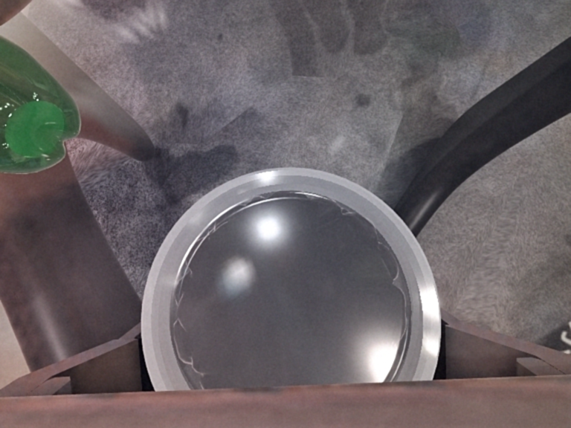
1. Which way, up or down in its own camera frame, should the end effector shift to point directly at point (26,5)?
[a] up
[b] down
[a] up
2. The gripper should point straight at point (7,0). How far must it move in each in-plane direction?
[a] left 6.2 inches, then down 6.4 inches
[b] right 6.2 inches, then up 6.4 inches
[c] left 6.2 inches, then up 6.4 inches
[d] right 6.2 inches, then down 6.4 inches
[c] left 6.2 inches, then up 6.4 inches
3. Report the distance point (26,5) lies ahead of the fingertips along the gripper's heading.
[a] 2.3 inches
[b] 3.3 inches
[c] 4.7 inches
[a] 2.3 inches
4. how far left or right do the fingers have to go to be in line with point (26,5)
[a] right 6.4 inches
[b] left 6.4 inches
[b] left 6.4 inches
